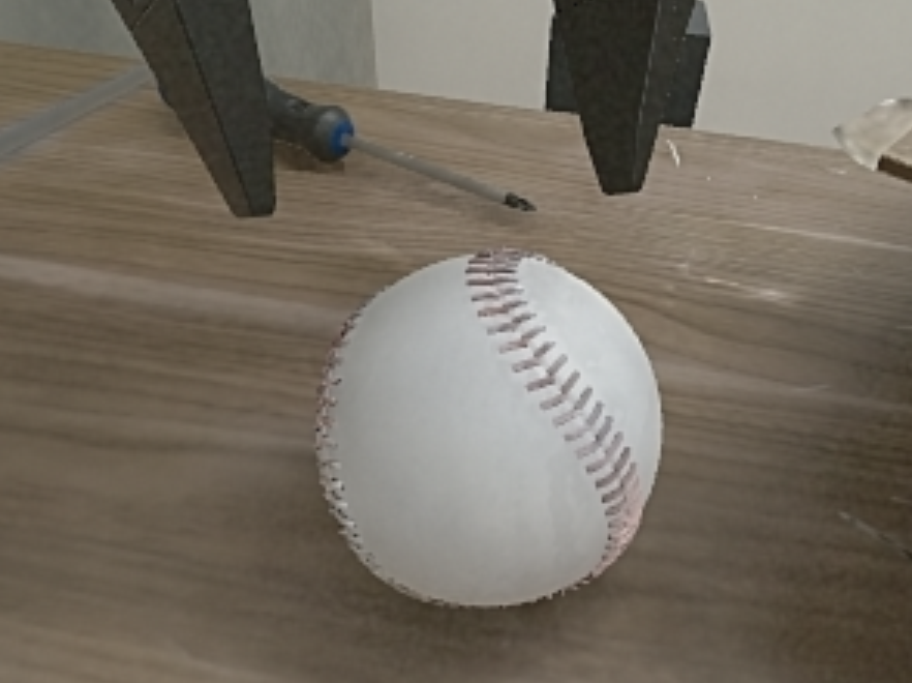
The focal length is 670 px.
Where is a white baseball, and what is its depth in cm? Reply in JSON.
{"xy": [535, 414], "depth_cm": 11.1}
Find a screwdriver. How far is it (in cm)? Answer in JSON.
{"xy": [336, 135], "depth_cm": 31.0}
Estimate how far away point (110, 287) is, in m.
0.235
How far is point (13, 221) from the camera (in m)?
0.265
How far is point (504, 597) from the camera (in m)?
0.122
